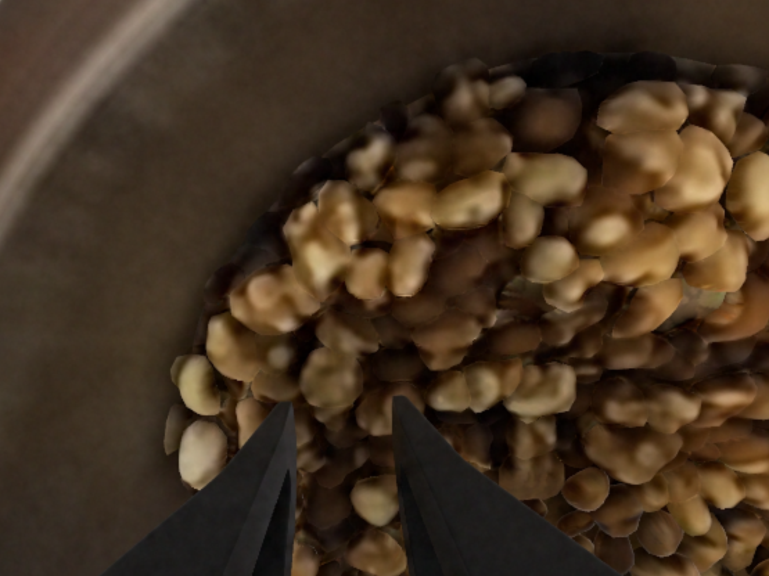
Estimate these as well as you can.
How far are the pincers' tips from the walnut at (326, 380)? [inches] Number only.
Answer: 0.4
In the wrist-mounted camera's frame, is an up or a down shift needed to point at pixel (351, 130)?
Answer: up
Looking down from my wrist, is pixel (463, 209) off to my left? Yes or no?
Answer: No.
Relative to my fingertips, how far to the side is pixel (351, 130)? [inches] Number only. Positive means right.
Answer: +0.1
